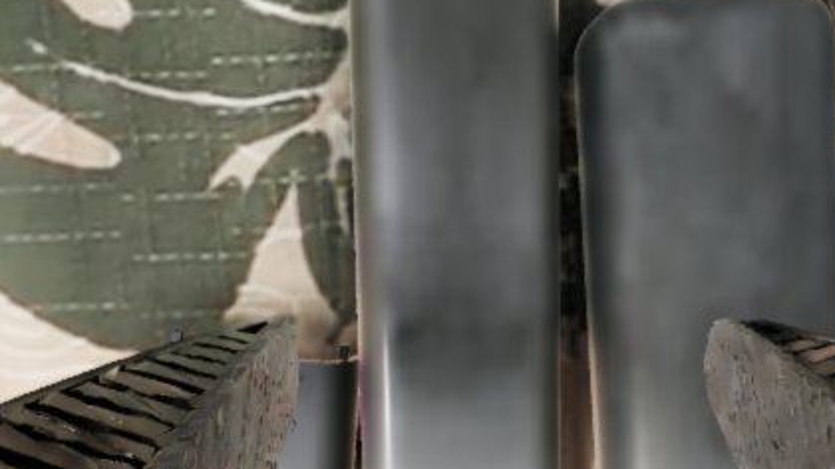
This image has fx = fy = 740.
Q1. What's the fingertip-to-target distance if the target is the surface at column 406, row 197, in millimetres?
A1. 38 millimetres.

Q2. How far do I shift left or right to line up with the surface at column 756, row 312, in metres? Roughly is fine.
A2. 0.05 metres to the right.

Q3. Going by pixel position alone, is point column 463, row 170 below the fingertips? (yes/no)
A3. No.

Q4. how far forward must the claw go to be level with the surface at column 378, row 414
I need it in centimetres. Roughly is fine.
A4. 2 centimetres.

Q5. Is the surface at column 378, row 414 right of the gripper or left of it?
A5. Left.

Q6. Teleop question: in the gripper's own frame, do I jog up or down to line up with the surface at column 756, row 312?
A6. Down.

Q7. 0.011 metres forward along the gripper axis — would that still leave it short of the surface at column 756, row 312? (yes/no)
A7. Yes.

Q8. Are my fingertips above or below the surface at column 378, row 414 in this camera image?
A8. Above.

